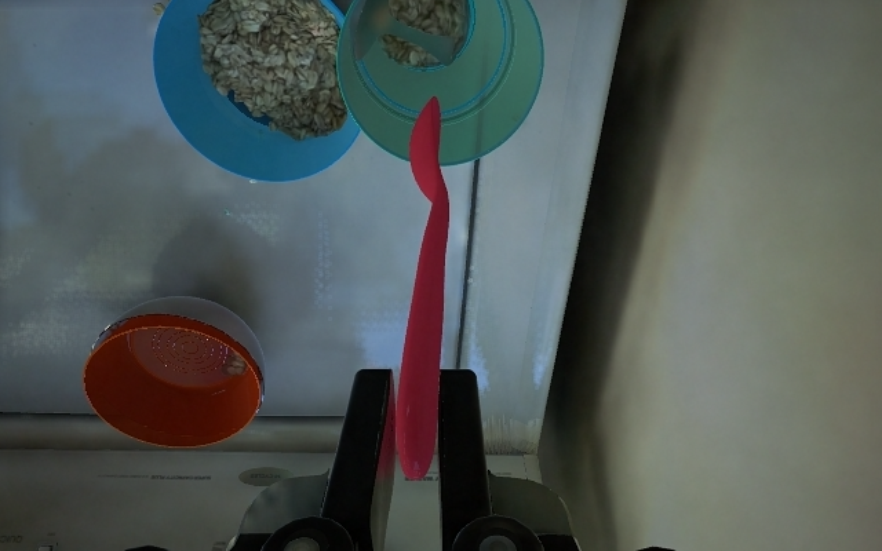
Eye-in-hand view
Would the gripper still be short of the bowl located at (x=204, y=316) after advancing 380 mm in the direction it points? Return a boolean.

False

Let me know the depth of the orange bowl located at (x=123, y=389).

445 mm from the camera.

How far across, left or right, is the bowl located at (x=204, y=316) from the jaws?

Estimate: 157 mm to the left.

In this wrist-cam shot, is the orange bowl located at (x=123, y=389) on the left or the right side of the fingers?

It's left for the orange bowl located at (x=123, y=389).

